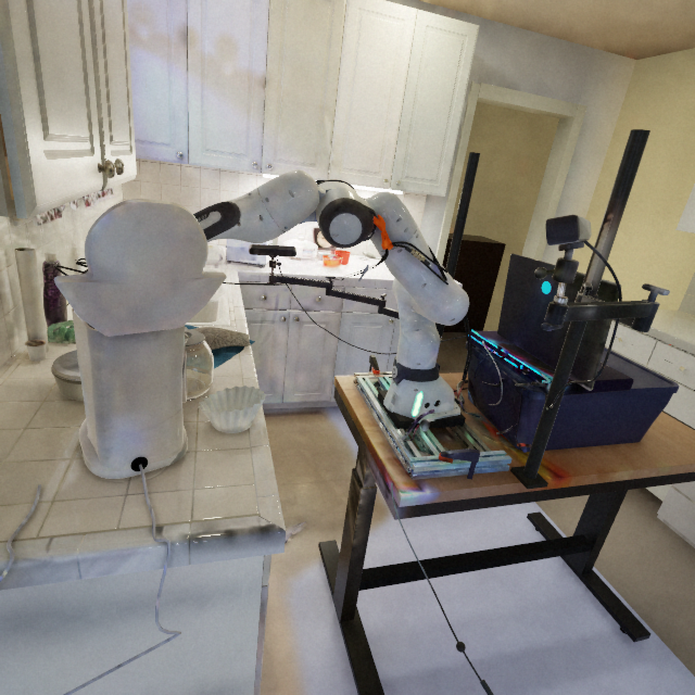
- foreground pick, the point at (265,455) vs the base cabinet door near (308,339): The point at (265,455).
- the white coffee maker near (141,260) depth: 0.58 m.
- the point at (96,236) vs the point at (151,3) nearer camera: The point at (96,236).
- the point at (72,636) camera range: 0.79 m.
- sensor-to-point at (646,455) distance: 1.28 m.
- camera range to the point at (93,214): 1.94 m.
